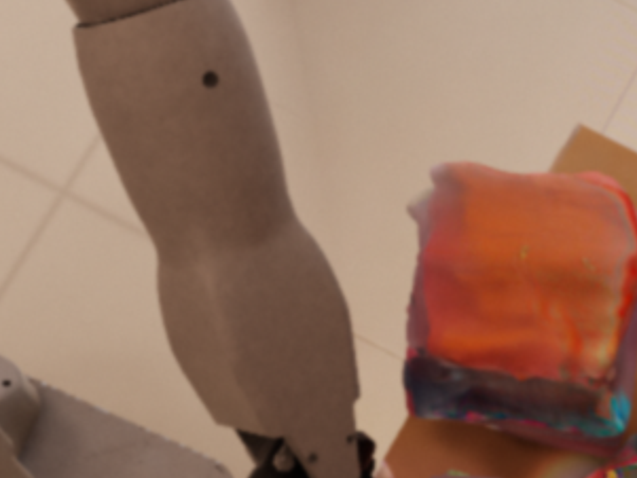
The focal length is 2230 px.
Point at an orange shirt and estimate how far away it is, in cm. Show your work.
Position in the image: (500, 256)
Edge pixels: (423, 262), (636, 287)
Size in pixels = √((636 − 423)² + (287 − 262)²) = 214 px
True size ≈ 18.7 cm
Distance from the camera = focal length × true size ÷ size in pixels = 2230 × 18.7 ÷ 214 = 194.9 cm
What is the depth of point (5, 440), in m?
2.190
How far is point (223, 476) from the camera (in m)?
2.811
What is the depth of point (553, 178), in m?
1.959
